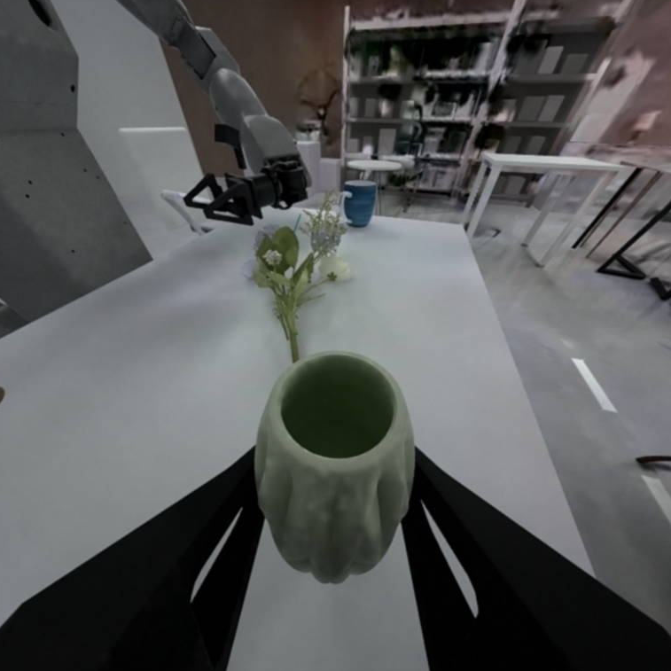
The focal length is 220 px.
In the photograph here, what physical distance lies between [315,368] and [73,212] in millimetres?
547

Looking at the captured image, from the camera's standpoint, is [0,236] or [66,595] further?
[0,236]

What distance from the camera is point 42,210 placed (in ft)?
1.041

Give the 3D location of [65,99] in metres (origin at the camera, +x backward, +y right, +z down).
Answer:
(-0.328, -0.399, -0.348)

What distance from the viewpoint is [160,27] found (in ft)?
1.635

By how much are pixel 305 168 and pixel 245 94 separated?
0.208m

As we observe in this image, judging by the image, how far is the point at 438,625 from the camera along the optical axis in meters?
0.063

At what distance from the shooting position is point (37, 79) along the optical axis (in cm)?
28.6

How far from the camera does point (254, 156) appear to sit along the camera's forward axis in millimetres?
492

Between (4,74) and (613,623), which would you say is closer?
(613,623)

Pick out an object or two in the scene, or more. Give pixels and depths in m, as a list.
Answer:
- blue mug (358, 209): 0.527 m
- pale green vase (314, 482): 0.042 m
- artificial flower bouquet (274, 243): 0.294 m

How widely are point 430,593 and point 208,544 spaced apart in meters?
0.068

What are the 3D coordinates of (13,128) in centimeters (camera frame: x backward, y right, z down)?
(-28.8, -41.6, -26.8)

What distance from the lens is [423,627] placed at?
6.7 cm

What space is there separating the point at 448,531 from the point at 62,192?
0.597m

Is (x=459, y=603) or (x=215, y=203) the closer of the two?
(x=459, y=603)

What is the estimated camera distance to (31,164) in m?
0.307

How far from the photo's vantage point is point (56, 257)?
13.24 inches
